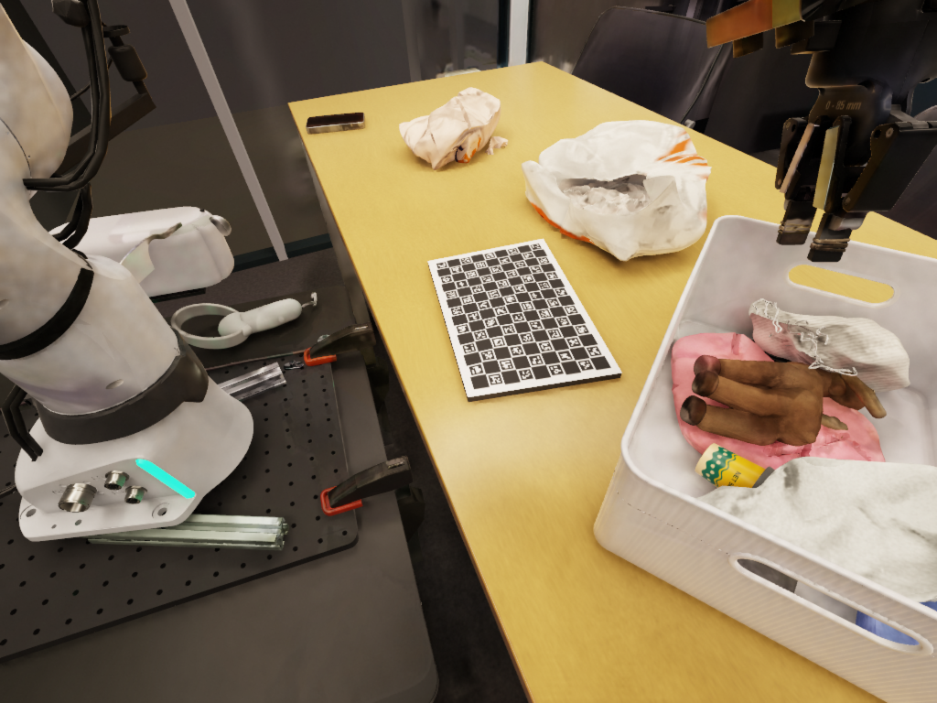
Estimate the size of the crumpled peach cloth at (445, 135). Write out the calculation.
Physical size ~ 23.9 cm
Edges: (413, 153), (500, 107)
Size in the image = sqrt((500 - 413)**2 + (153 - 107)**2) = 98 px
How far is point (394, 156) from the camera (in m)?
1.041
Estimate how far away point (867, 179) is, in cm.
29.5
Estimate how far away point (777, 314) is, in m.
0.471
